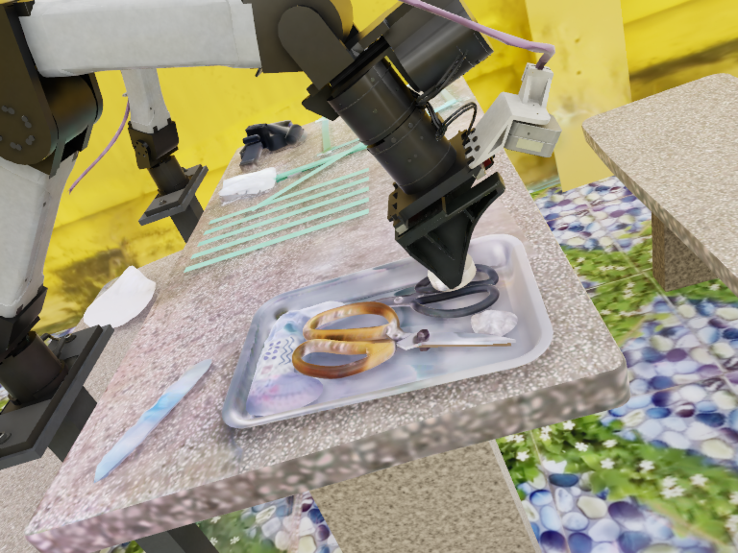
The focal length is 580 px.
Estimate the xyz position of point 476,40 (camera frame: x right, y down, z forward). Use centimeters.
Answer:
(7.7, -16.9, 42.0)

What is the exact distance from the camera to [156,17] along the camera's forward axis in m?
0.433

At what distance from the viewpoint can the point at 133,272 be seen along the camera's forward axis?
1.480 meters

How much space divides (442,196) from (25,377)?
0.517 m

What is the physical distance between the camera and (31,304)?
634mm

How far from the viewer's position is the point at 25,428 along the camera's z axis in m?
0.629

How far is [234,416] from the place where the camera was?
52.1 centimetres

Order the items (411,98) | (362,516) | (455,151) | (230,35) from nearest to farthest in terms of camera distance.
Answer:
(230,35), (411,98), (455,151), (362,516)

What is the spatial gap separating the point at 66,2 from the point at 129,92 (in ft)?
2.293

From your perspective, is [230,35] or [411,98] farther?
[411,98]

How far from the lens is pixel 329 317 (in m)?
0.600

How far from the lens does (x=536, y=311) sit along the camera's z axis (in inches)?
19.22

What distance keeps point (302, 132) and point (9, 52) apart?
2.684ft

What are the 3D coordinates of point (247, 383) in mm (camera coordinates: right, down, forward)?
(-118, 104, 568)

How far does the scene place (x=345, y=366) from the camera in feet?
1.724

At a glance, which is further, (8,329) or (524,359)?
(8,329)

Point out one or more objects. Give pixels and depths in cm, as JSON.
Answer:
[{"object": "black scissors", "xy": [392, 301], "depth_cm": 60.0}, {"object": "brown handled scissors", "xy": [381, 348], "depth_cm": 53.0}, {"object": "long pale blue strip", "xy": [140, 433], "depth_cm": 56.2}]

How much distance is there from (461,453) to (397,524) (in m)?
0.163
